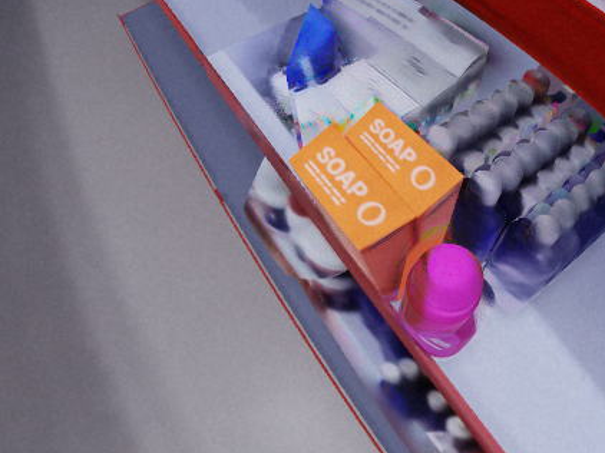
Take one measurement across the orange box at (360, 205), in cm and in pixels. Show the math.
Physical size ≈ 13.4 cm
Edge pixels: (312, 140), (405, 264)
Apparent size = √((405 − 312)² + (264 − 140)²) = 155 px
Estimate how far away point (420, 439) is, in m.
0.60
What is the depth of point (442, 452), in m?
0.56
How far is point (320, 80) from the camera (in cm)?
44.7
